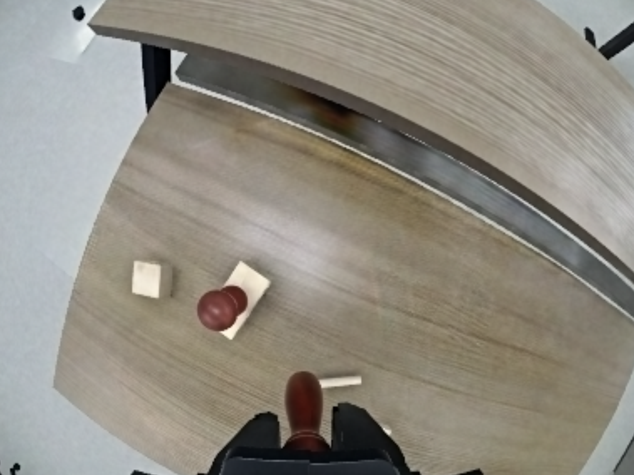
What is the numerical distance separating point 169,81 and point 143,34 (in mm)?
155

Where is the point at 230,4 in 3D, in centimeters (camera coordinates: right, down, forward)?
(-5.1, -14.1, 14.1)

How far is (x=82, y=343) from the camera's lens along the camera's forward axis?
0.26 m

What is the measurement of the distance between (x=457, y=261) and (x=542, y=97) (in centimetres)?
17.1

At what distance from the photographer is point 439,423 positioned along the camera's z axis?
26.6 centimetres

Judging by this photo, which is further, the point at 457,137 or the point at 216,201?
the point at 216,201

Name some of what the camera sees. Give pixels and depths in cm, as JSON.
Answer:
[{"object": "rectangular wooden block", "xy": [253, 276], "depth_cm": 23.7}, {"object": "dark red pin", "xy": [298, 407], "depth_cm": 11.4}, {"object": "wooden cube block", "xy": [148, 275], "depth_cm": 23.4}]

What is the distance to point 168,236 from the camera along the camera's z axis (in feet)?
0.87

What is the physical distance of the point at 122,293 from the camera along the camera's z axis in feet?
0.86

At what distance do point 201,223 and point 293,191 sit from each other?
90 millimetres

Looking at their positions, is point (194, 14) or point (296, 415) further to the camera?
point (194, 14)

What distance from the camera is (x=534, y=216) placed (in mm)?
279

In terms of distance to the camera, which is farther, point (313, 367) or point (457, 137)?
point (313, 367)

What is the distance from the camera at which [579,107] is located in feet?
0.48

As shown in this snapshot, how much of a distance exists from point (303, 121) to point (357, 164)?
0.07 meters

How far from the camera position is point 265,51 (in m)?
0.14

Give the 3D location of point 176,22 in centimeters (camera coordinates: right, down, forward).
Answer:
(-8.5, -13.1, 13.9)

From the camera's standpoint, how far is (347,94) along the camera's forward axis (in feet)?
0.47
